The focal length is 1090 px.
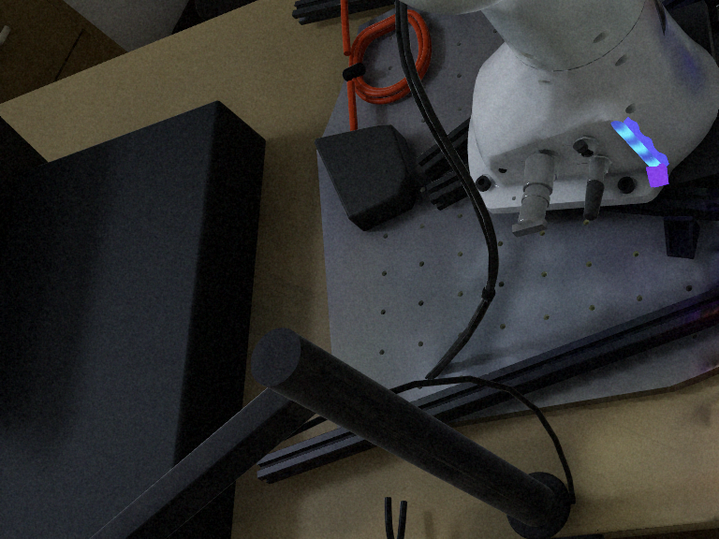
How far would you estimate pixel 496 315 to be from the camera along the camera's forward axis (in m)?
0.94

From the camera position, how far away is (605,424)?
85.6 centimetres

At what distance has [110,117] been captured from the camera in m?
1.39

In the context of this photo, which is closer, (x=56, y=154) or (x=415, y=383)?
(x=415, y=383)

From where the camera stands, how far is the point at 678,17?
0.93m

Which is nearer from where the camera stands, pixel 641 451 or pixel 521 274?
pixel 641 451

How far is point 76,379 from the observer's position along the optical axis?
107.8 cm

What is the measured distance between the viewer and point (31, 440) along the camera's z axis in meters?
1.08

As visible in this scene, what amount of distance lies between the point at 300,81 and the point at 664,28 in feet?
1.65

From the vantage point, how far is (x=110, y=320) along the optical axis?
42.81 inches

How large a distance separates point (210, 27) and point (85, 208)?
0.31m

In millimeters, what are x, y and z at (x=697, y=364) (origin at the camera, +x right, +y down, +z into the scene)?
(255, 72, 823)

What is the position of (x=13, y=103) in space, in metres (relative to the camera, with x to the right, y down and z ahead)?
(-0.483, -0.232, 1.525)

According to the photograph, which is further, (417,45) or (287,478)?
(417,45)

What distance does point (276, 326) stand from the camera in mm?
1085

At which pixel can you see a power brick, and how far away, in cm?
(367,169), 105.0 cm

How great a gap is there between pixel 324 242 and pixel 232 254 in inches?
3.79

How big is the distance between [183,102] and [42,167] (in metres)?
0.18
